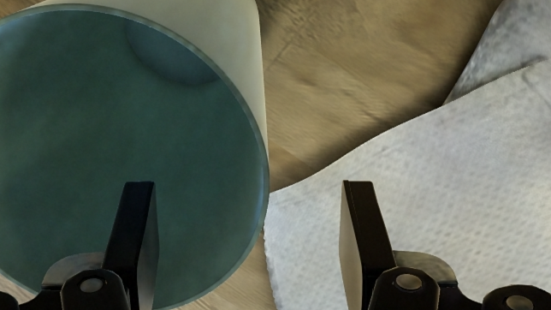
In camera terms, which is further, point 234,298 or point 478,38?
point 234,298

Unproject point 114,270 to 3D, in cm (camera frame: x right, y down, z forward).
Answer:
(-3.2, 2.3, 15.4)

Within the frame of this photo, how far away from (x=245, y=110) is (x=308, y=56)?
0.133 metres

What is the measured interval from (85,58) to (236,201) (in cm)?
8.9

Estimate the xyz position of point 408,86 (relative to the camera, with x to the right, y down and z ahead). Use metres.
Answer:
(0.053, -0.028, 0.315)

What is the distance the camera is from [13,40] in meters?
0.215

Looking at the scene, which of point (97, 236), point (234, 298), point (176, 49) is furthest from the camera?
point (234, 298)

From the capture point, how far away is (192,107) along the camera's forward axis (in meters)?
0.304

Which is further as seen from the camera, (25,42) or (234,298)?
(234,298)

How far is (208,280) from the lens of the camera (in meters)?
0.212

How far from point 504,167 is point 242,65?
14.5 cm

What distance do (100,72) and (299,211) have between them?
100 mm

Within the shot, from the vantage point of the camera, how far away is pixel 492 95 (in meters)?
0.295

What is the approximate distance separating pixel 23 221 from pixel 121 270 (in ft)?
0.281

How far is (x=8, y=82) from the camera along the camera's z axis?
0.750ft

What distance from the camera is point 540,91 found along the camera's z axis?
29.2 cm

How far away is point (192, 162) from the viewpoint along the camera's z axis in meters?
0.271

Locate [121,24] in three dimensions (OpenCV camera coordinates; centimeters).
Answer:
(-6.1, -5.2, 30.7)

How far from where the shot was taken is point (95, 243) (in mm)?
237

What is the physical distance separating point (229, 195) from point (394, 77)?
0.107 m

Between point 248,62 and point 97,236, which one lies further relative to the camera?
point 97,236

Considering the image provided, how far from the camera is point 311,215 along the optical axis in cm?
32.6

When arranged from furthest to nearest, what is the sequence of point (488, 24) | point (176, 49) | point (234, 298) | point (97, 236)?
point (234, 298), point (176, 49), point (488, 24), point (97, 236)
